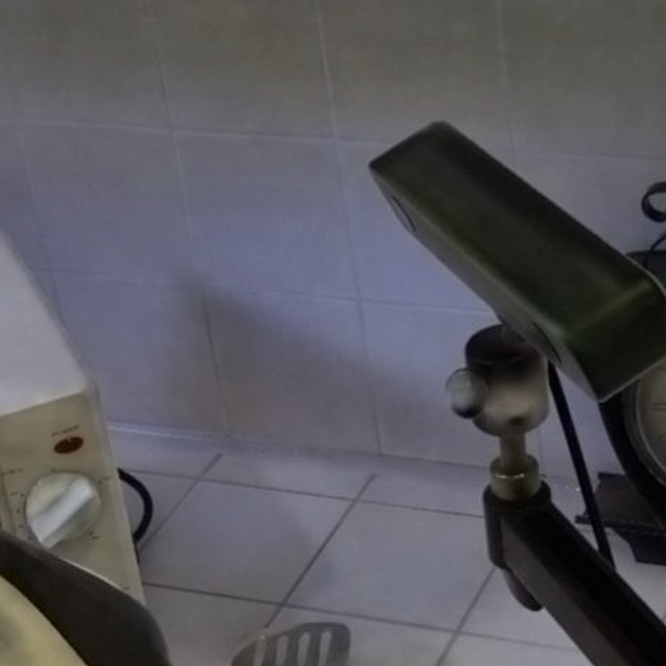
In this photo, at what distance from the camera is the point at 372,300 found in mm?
1254

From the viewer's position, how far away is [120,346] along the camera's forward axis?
1358 millimetres

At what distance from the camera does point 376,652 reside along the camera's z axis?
45.19 inches

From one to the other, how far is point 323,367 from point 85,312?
17.2cm

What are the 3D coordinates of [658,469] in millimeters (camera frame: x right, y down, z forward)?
(185, 78, 1147)

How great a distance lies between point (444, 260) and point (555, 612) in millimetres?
123

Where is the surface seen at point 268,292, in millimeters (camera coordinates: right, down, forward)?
(-40, -26, 1284)

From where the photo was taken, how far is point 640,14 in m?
1.08

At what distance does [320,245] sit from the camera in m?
1.25

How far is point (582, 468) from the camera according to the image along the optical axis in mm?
699

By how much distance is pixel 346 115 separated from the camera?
3.914 ft

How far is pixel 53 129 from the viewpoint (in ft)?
4.23

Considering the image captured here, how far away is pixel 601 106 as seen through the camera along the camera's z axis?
112.0cm

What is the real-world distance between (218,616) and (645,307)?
66.8cm

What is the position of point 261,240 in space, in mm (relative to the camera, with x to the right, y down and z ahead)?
(-44, -57, 1265)

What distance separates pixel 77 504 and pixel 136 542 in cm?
21.5
